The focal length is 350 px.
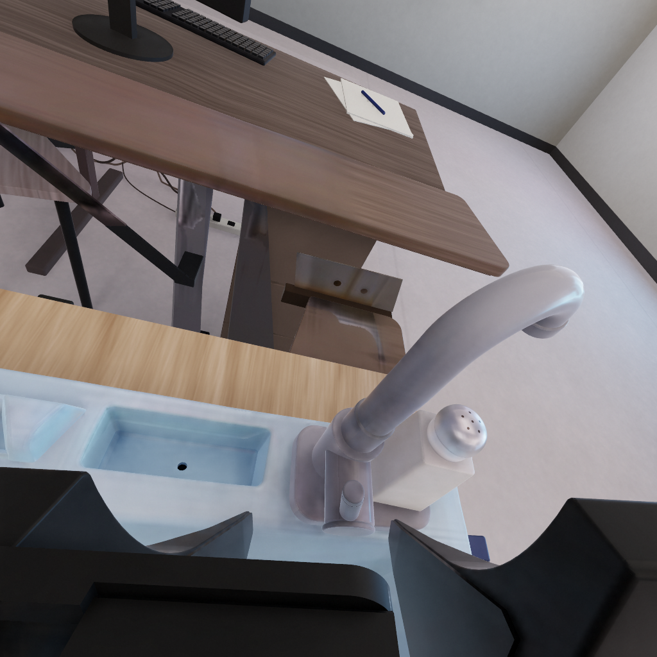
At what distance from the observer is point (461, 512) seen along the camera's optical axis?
0.771 feet

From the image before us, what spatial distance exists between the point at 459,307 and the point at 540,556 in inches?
3.14

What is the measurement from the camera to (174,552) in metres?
0.077

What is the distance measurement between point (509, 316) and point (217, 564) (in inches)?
4.26

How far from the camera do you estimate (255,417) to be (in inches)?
8.85

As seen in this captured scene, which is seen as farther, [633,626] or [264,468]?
[264,468]

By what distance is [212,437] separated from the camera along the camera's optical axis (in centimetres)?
23.3

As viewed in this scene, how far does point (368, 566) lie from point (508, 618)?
20.5 centimetres

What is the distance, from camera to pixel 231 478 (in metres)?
0.233

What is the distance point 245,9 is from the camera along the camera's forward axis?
73.7 cm

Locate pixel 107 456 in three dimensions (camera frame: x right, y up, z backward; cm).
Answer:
(-13.5, -7.8, -21.7)

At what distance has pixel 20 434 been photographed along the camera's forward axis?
0.534 feet

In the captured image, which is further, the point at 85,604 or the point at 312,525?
the point at 312,525

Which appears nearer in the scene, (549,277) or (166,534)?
(549,277)

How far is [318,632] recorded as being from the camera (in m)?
0.032

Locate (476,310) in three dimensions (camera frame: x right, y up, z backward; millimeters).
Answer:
(48, 6, -116)

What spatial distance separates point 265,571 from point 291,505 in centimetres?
17.8
